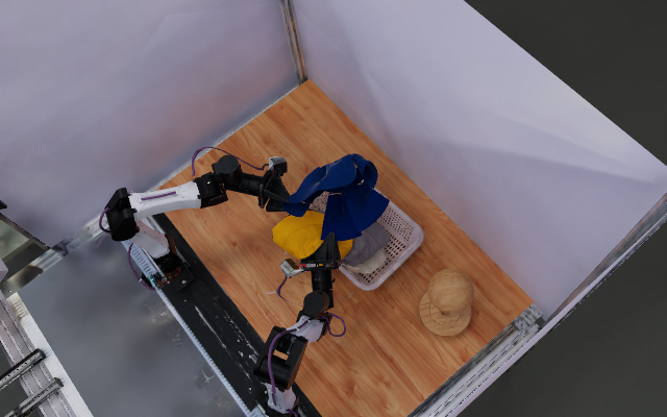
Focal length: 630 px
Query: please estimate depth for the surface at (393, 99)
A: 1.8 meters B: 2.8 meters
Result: A: 1.8 meters
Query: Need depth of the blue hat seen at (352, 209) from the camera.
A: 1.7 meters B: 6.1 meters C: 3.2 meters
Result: A: 1.7 meters
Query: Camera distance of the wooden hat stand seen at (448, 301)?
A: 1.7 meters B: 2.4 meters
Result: A: 1.7 meters
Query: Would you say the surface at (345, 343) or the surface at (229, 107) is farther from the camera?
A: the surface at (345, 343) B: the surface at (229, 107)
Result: B: the surface at (229, 107)
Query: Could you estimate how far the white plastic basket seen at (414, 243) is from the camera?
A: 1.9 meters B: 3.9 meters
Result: A: 1.9 meters
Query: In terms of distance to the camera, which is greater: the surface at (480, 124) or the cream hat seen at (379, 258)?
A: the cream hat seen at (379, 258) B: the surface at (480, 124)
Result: A: the cream hat seen at (379, 258)
